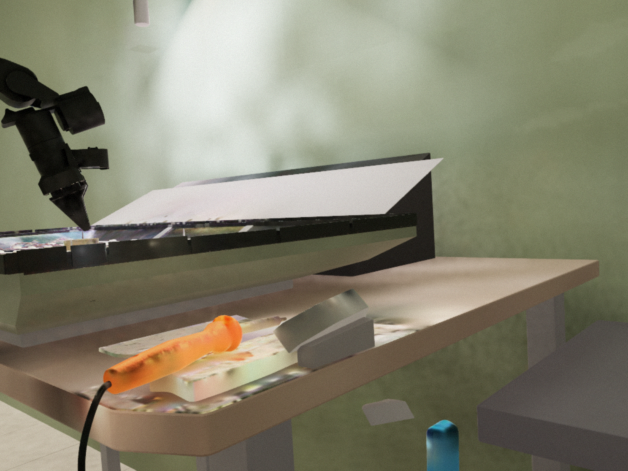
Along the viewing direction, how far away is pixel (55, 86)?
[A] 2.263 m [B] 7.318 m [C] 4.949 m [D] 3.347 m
[A]
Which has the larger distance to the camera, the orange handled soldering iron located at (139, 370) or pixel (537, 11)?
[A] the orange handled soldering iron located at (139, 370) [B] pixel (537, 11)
[B]
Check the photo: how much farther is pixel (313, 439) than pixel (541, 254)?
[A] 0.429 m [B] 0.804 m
[A]
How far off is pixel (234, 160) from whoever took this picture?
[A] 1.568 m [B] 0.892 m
[A]
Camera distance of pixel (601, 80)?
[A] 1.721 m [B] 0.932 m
[B]
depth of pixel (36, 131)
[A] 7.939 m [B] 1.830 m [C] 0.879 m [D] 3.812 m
[C]
